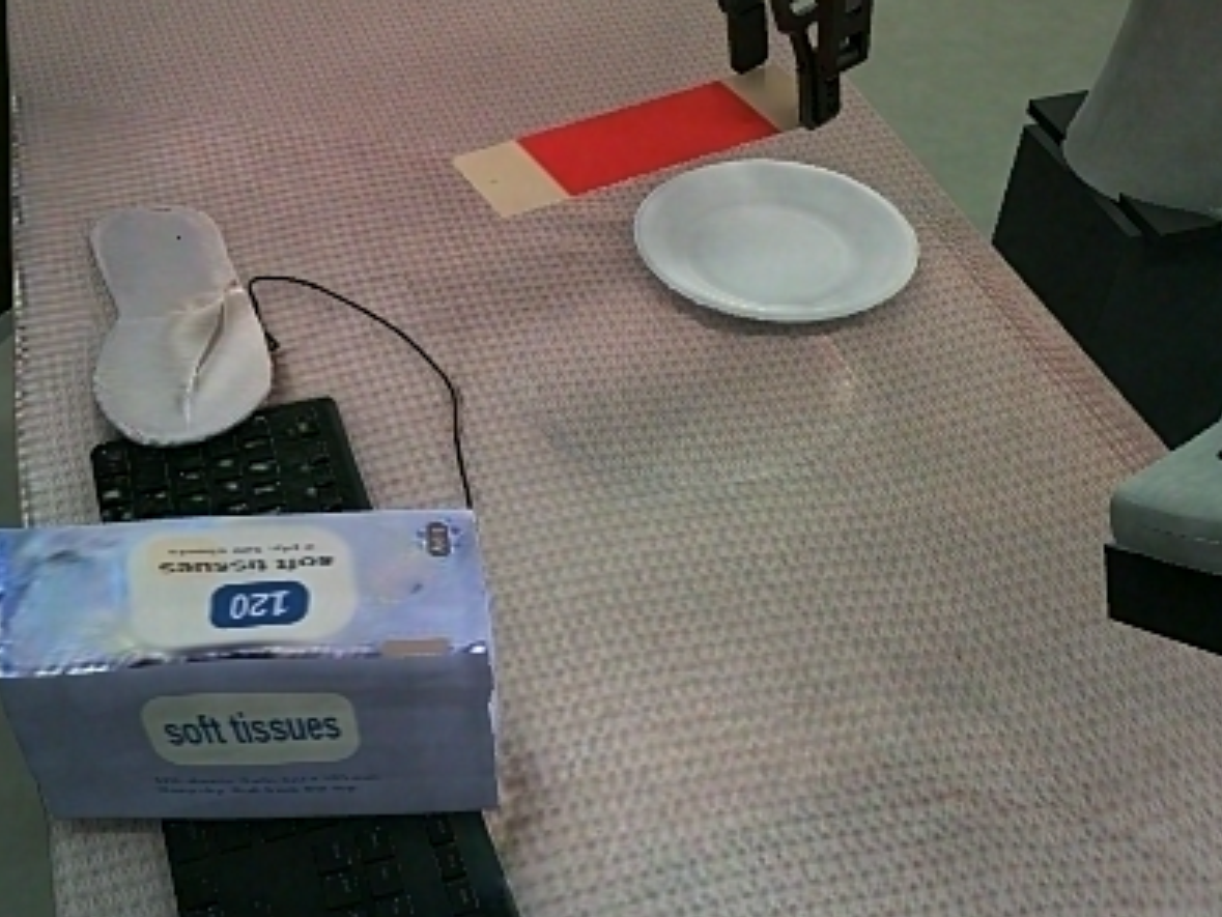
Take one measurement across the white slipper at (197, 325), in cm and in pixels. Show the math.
True span ≈ 9.3 cm
Edges: (112, 327), (260, 324)
Span in pixels = √((260 − 112)² + (327 − 324)²) = 148 px
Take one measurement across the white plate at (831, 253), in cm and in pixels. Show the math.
True span ≈ 17.6 cm
Edges: (635, 240), (916, 240)
Span in pixels = 916 − 635 = 281 px
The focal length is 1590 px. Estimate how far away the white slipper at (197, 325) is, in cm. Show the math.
Distance = focal length × true span / span in pixels = 1590 × 9.3 / 148 = 99.9 cm
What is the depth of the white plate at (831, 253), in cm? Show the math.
Distance = focal length × true span / span in pixels = 1590 × 17.6 / 281 = 99.6 cm
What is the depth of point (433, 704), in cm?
65.9
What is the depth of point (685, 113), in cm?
89.1
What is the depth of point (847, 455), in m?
0.895
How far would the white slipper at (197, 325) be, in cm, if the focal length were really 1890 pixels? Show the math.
Distance = focal length × true span / span in pixels = 1890 × 9.3 / 148 = 118.8 cm
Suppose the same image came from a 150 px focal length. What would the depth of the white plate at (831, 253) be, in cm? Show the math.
Distance = focal length × true span / span in pixels = 150 × 17.6 / 281 = 9.4 cm
